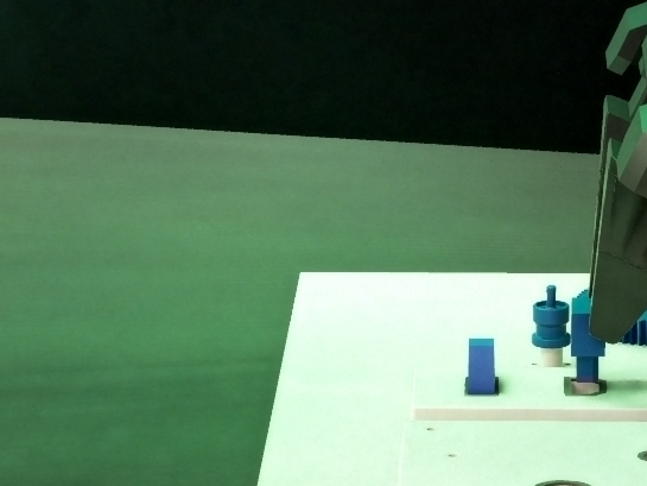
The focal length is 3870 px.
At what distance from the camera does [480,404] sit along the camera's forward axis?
1371mm

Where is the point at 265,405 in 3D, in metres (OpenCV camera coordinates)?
(-0.021, 0.060, 1.422)

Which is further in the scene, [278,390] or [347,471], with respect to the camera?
[278,390]

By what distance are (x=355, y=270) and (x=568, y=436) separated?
0.284 meters

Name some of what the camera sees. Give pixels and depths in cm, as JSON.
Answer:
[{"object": "small blue block", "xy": [480, 352], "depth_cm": 138.4}, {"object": "small blue cylinder", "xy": [549, 323], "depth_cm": 142.6}]

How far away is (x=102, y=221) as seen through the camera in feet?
5.524

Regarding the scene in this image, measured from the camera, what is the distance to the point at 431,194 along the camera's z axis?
1725 millimetres

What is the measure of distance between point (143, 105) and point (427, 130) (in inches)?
6.73

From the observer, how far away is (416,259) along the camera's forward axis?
1.618 m

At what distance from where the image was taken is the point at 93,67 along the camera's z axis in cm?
223.9

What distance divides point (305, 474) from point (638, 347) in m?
0.195

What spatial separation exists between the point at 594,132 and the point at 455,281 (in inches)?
24.22

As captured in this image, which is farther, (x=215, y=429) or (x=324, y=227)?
(x=324, y=227)

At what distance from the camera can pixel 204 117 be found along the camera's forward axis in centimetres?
222.8

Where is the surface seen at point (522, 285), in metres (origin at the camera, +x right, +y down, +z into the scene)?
(0.080, 0.017, 1.554)

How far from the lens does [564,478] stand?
1.290 meters

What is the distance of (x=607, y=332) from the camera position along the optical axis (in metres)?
1.369

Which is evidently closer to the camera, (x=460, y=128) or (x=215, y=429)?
(x=215, y=429)
